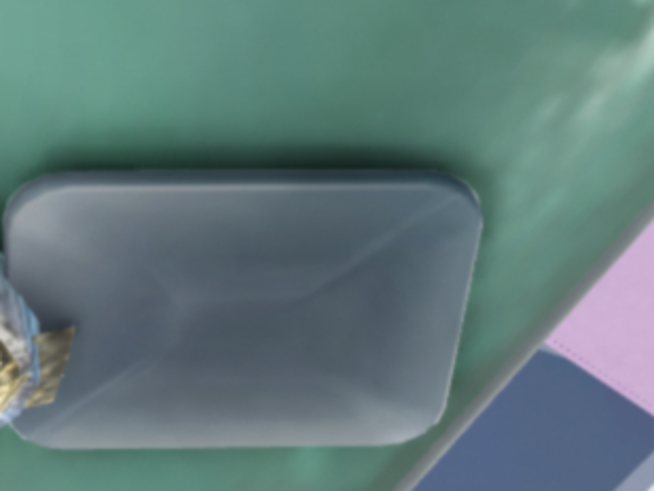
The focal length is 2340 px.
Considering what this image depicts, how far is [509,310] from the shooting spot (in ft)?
0.695

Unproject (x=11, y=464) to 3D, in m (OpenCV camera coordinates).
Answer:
(-0.031, 0.021, 0.226)

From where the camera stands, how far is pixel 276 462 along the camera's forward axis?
0.745 feet

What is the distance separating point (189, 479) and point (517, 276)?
0.136 feet

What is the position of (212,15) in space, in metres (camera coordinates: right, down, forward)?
(-0.009, -0.018, 0.185)

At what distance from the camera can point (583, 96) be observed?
0.193m

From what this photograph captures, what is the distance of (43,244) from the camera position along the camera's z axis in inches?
7.69

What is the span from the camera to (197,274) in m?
0.200

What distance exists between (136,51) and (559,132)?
0.036 m

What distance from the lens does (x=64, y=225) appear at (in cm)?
19.4

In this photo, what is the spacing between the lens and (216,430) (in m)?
0.216

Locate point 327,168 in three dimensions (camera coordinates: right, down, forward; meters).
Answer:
(0.000, -0.007, 0.198)

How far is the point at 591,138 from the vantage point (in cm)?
19.7

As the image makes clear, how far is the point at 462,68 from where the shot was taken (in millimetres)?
190
